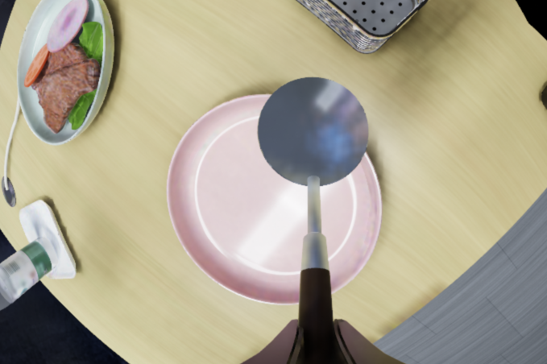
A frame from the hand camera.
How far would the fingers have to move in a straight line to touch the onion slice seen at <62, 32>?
41.7 centimetres

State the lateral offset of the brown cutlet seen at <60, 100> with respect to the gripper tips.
left: 30.3 centimetres

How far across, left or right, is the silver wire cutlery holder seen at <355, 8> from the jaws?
right: 3.8 centimetres

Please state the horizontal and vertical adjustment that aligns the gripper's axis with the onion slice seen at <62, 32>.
left: 30.5 centimetres, up: 21.6 centimetres

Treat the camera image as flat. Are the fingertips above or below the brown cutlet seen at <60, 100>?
below

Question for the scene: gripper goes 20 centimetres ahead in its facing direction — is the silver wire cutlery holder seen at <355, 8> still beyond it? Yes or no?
no

